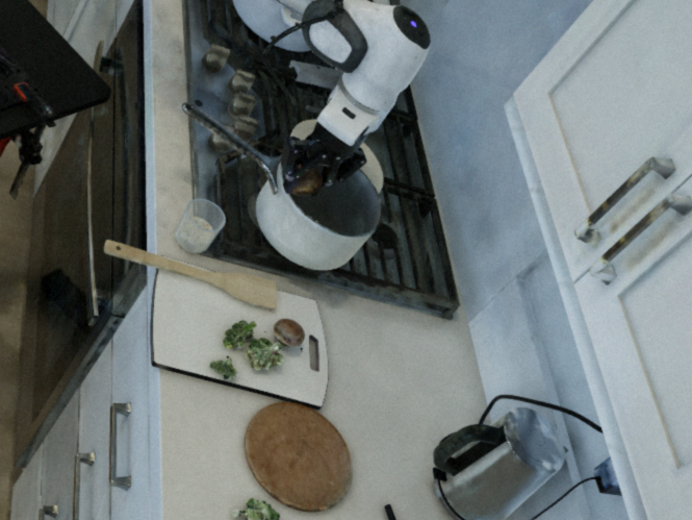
Depth of the steel electric kettle at x=465, y=463 from the viewer? Roughly is fine.
Answer:
Close to 1.7 m.
Report the depth value at the surface at x=557, y=395. Roughly is fine.
Answer:
About 1.8 m from the camera.
Estimate the distance between the camera and the surface at x=126, y=56. Roughly is fine.
Answer:
2.3 m, roughly.
